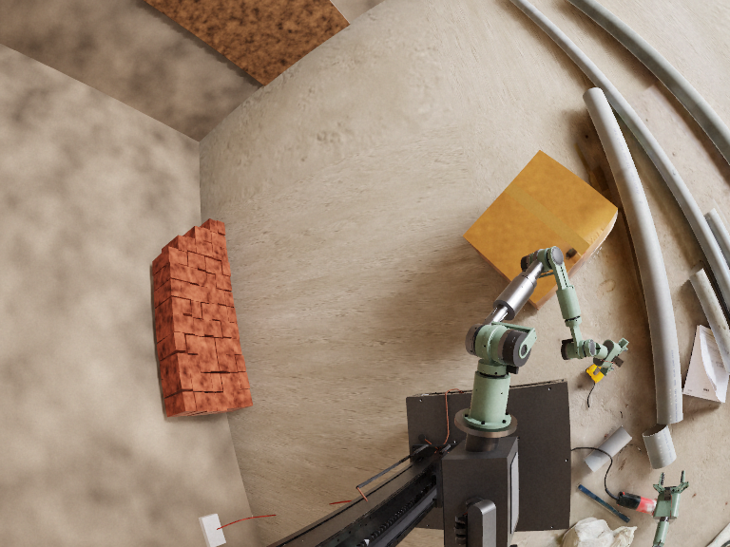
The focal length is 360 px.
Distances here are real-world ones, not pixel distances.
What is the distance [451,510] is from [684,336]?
3.889ft

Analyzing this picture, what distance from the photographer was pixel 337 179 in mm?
2119

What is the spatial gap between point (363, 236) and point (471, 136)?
788mm

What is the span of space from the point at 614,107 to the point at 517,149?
1.839 feet

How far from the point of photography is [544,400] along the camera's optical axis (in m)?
1.031

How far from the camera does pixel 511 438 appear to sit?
904mm

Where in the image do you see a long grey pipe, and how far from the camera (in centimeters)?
[715, 257], 99.4 centimeters

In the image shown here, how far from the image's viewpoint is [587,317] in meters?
1.311

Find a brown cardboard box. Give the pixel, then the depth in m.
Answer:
(579, 226), 1.132 m

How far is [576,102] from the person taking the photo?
1.471 m

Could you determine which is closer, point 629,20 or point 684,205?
point 684,205

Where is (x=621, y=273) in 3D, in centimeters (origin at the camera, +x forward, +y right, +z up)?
(126.6, 107.5, 0.2)

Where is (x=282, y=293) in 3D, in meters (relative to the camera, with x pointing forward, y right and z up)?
(2.158, -0.497, -0.123)

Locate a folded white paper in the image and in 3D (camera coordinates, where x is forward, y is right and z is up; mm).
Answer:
[710,367], at (951, 1380, -374)

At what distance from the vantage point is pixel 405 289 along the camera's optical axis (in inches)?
69.41

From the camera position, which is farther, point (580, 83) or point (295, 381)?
point (295, 381)

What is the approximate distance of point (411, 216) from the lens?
182.4 centimetres

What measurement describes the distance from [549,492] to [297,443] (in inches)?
55.40

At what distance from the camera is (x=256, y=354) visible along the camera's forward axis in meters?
2.180

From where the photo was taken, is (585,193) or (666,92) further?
(666,92)
